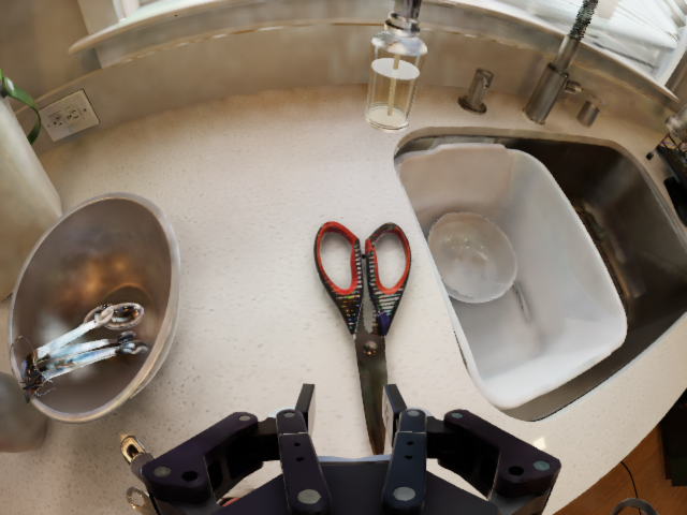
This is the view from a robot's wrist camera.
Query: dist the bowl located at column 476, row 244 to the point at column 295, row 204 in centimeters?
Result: 37.9 centimetres
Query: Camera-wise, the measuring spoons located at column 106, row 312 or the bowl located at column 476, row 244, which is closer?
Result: The measuring spoons
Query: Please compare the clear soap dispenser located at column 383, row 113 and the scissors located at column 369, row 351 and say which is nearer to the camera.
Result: The scissors
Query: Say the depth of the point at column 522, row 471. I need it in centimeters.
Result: 6.9 centimetres
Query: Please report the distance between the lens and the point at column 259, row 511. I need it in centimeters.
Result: 6.2 centimetres
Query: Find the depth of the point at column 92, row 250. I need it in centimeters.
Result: 24.0 centimetres
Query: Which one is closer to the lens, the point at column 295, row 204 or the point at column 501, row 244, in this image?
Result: The point at column 295, row 204
